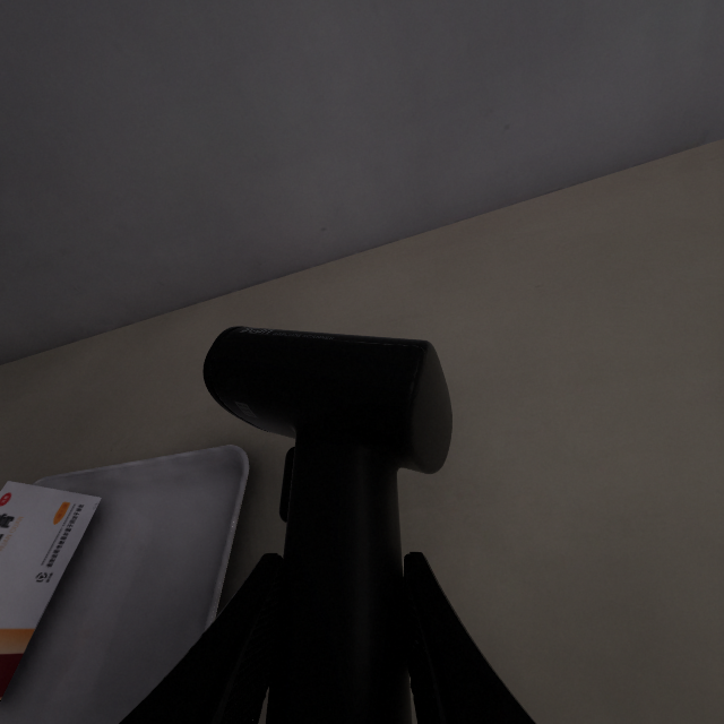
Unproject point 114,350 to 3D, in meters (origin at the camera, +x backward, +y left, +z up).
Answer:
(-0.468, 0.364, 0.017)

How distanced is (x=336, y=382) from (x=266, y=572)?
5.8 cm

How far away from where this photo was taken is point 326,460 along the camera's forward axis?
0.11m

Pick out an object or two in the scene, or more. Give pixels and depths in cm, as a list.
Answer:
- black barcode scanner (353,583): 8.7 cm

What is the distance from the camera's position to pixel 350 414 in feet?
0.33

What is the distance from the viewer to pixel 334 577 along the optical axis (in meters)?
0.09

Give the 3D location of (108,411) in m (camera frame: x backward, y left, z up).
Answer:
(-0.376, 0.300, -0.058)

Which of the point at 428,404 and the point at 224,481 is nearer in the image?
the point at 428,404

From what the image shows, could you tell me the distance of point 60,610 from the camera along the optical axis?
230mm

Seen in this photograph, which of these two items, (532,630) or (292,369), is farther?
(532,630)

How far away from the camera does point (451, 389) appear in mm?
240

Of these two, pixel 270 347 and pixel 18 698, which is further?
pixel 18 698

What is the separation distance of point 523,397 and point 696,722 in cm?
14.9

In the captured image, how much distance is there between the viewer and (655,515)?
0.520 ft

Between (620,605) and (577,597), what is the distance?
0.054ft

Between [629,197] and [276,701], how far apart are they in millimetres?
432

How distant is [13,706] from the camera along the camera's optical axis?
200 mm

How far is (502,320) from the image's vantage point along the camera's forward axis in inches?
10.41
